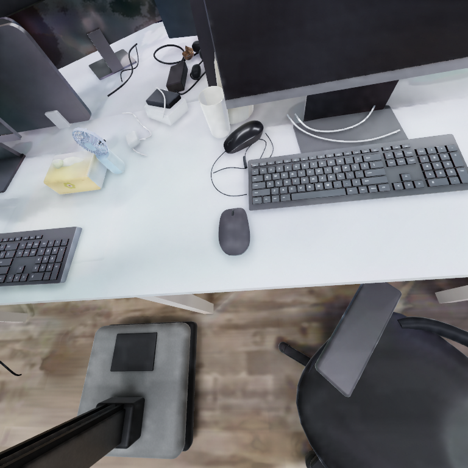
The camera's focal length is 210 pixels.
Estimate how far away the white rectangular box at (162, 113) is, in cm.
68.1
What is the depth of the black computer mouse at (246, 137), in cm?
55.8
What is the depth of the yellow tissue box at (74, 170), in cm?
57.6
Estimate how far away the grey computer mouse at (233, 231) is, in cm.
43.4
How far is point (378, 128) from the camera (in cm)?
48.9
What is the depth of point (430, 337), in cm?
56.1
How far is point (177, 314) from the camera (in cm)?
115.4
